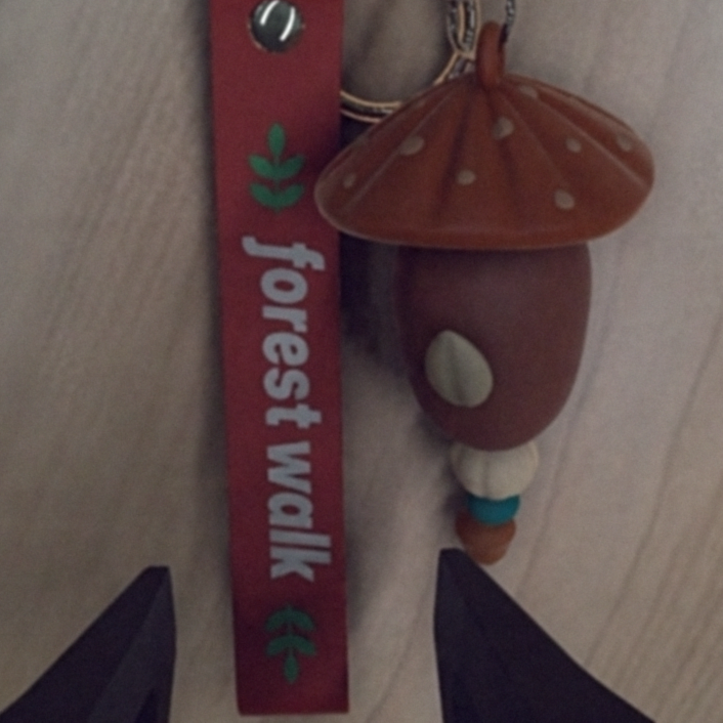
The TCP reaches the spot at pixel (718, 393) after a tool-frame translation of 2.4 in right, 0.7 in up and 0.8 in forward.
The TCP reaches the spot at pixel (114, 310) after a tool-frame translation of 1.0 in left, 1.2 in up and 0.9 in forward.
The along-axis distance from the fingertips to the spot at pixel (133, 575) works out to 0.6 in.
To center on the spot at pixel (133, 575), the arm must translate left.
